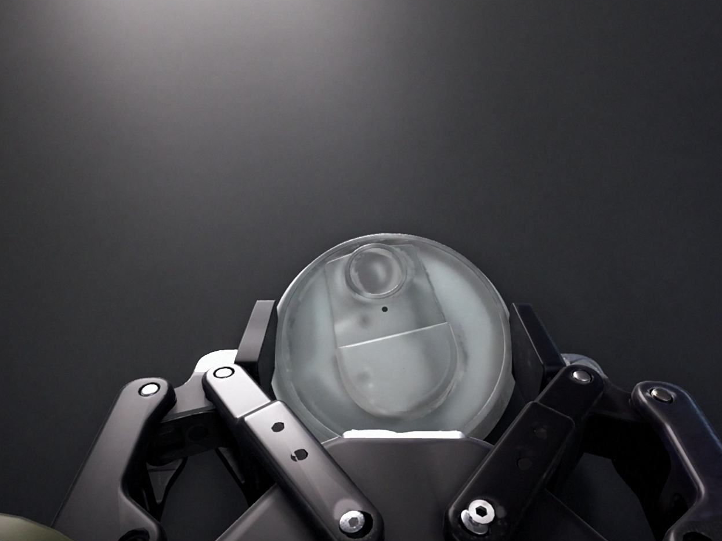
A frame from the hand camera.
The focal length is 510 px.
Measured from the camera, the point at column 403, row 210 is 24.4 centimetres away.
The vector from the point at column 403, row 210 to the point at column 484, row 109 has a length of 8.7 centimetres.
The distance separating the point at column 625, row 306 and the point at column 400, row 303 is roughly 9.5 centimetres.
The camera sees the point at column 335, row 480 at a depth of 10.3 centimetres.
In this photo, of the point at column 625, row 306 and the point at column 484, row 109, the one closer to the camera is the point at column 625, row 306.
